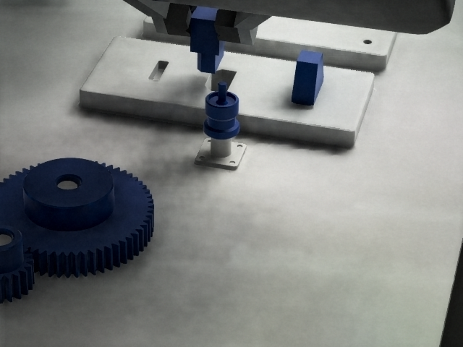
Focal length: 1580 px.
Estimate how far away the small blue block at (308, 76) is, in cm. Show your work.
Actual span ~ 2.3 cm
Edges: (305, 104), (312, 51)
Span in pixels = sqrt((312 - 305)**2 + (104 - 51)**2) = 53 px
Depth = focal length * actual span / span in pixels = 1580 * 2.3 / 53 = 68.6 cm
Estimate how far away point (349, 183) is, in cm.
61.7
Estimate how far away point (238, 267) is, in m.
0.570
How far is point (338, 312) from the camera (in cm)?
54.9
